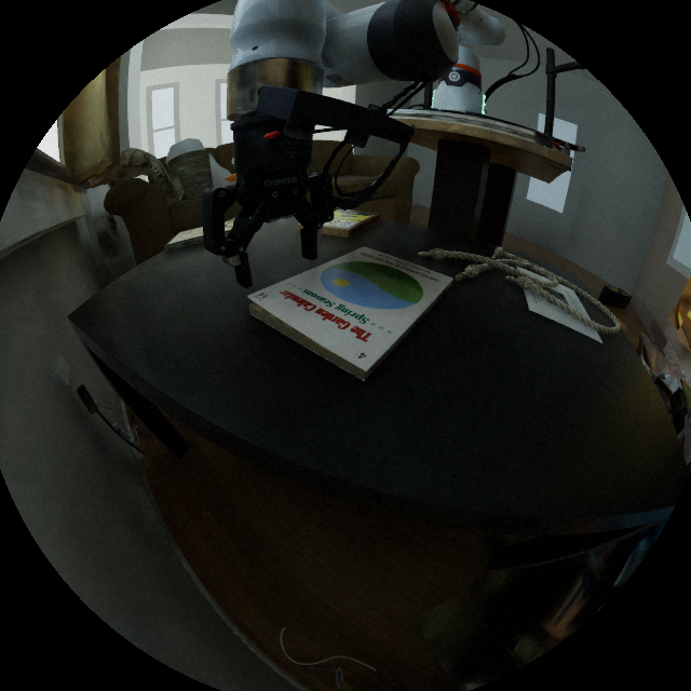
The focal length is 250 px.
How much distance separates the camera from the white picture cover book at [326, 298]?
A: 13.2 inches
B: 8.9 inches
B: 8.9 inches
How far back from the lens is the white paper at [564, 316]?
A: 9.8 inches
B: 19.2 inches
A: 9.8 inches
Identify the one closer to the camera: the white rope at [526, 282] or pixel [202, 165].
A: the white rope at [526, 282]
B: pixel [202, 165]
A: the white rope at [526, 282]
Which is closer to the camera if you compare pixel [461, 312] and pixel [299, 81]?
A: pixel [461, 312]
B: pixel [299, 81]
B: pixel [299, 81]
